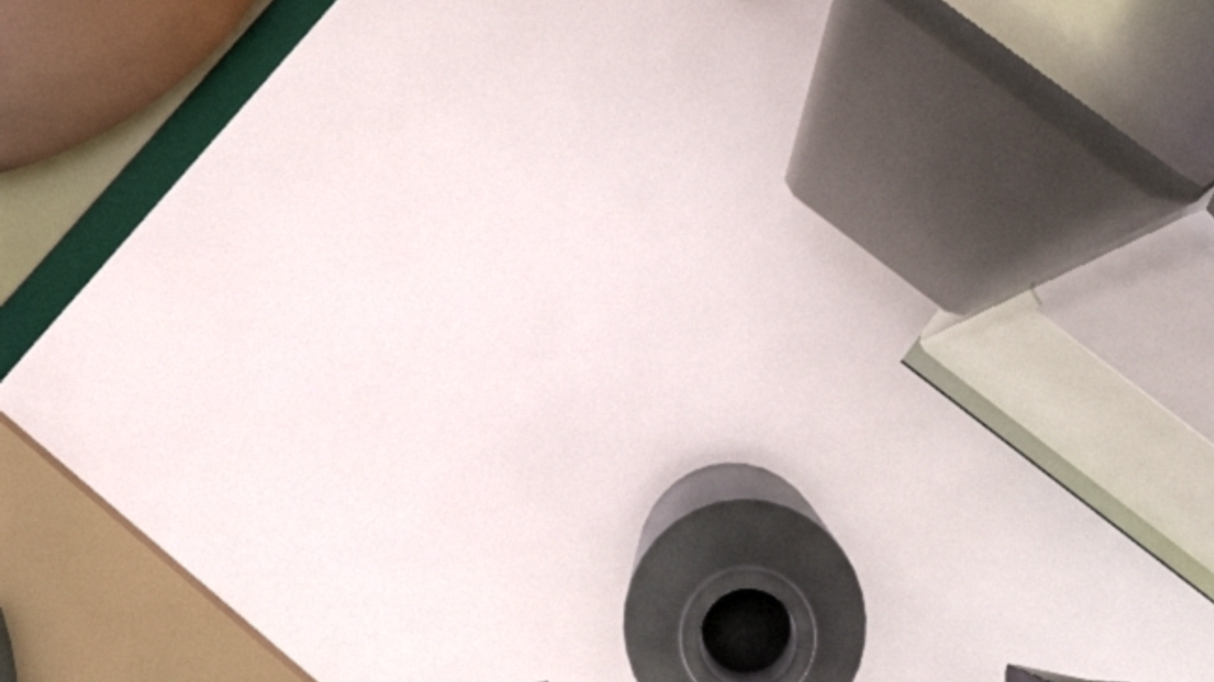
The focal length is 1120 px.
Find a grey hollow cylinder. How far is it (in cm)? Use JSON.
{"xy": [736, 548], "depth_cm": 23.8}
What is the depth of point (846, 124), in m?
0.231
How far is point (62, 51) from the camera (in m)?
0.371
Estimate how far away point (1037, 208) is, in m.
0.199
